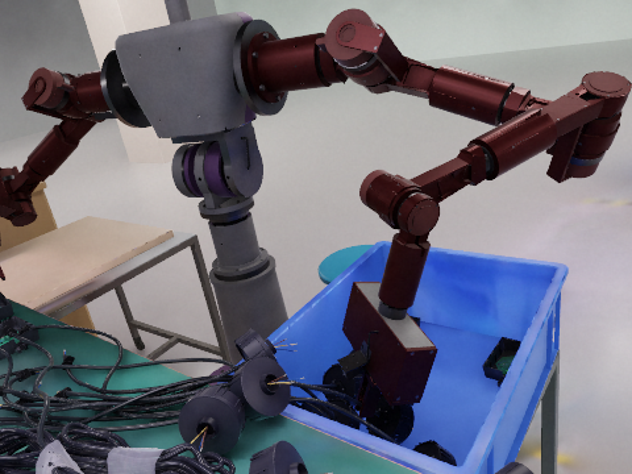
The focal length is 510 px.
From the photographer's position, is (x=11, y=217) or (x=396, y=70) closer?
(x=396, y=70)

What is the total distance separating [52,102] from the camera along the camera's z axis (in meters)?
1.149

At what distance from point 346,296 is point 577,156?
442 millimetres

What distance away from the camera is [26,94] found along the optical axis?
116.2cm

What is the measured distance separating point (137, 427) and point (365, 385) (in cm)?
30.3

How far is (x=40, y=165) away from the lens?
4.338ft

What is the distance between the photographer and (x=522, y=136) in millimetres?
659

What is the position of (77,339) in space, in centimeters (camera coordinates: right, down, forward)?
(-40.8, 17.4, 87.3)

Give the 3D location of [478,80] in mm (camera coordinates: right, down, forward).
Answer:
(265, -254, 832)

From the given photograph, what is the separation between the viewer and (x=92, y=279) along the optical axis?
1522mm

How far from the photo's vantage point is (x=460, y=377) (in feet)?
2.852

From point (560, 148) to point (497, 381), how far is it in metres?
0.388

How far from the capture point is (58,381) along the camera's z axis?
2.511ft

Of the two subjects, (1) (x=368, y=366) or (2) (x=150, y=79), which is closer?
(1) (x=368, y=366)

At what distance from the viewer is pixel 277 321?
1220 millimetres

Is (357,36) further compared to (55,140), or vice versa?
(55,140)

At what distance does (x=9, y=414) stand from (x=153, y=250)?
0.974 m

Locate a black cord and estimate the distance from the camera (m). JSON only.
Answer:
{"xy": [250, 378], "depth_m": 0.590}
